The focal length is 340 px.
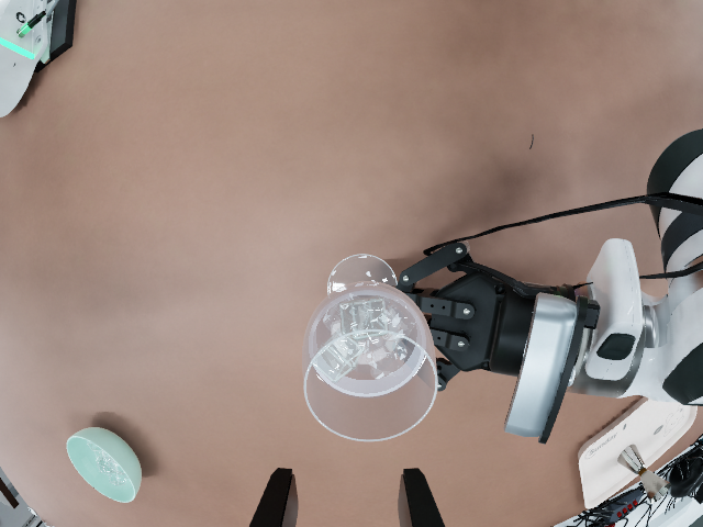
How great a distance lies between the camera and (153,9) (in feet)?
0.927

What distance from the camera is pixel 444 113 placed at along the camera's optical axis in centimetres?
31.1

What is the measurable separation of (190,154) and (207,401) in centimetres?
29.5

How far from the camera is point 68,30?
0.270 metres

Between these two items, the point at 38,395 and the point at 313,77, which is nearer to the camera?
the point at 313,77

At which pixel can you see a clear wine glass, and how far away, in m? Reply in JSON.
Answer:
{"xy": [398, 359], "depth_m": 0.201}

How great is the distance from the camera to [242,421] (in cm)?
37.6

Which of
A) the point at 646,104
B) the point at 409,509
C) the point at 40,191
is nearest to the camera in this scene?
the point at 409,509

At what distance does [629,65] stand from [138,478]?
911 mm

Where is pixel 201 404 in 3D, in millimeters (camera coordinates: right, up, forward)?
(-190, -179, 373)

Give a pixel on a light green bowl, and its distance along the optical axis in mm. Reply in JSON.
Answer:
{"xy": [86, 464], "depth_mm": 360}

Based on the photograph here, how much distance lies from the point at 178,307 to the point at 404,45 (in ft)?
1.249

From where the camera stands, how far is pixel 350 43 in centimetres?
29.7

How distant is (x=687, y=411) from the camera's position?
1.262 ft

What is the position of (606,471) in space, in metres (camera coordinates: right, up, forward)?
(0.462, -0.377, 0.401)

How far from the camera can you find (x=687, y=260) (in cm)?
12.6

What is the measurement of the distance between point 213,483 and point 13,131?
24.93 inches

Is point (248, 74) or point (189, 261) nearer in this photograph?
point (248, 74)

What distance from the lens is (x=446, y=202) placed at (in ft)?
1.073

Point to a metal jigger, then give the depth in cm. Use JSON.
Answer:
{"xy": [628, 458], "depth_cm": 37.2}
